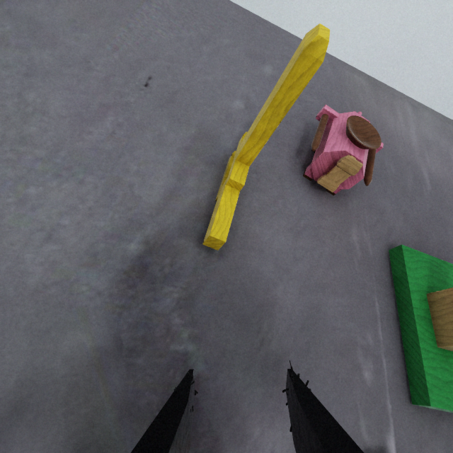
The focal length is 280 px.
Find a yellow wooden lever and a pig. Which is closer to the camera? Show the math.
Yellow wooden lever: at (279, 100), depth ≈ 16.5 cm
Pig: at (330, 146), depth ≈ 24.9 cm
Comparison: 16.5 < 24.9
Closer: yellow wooden lever
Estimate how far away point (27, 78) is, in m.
0.21
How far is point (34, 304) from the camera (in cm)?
15.4
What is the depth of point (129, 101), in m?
0.24
